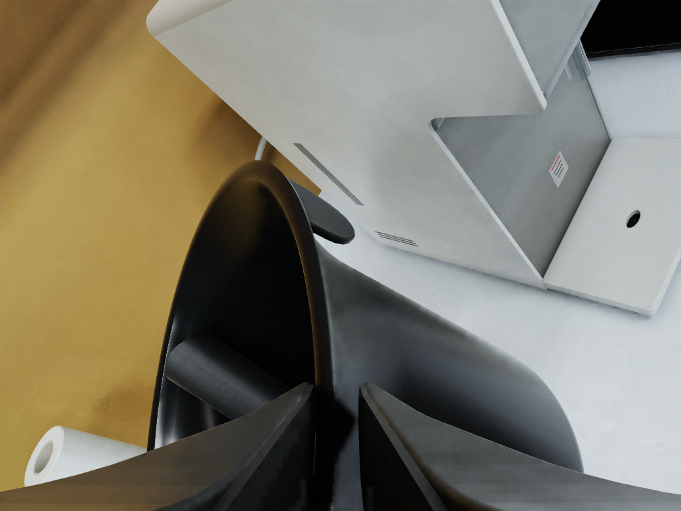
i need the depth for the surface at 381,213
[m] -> 0.526m
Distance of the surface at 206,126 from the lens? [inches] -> 23.3in
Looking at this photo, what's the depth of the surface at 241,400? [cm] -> 20.8cm
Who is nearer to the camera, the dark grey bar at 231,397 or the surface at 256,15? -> the dark grey bar at 231,397
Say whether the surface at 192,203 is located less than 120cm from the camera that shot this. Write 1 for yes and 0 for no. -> 1
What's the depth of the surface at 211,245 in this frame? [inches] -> 8.1in
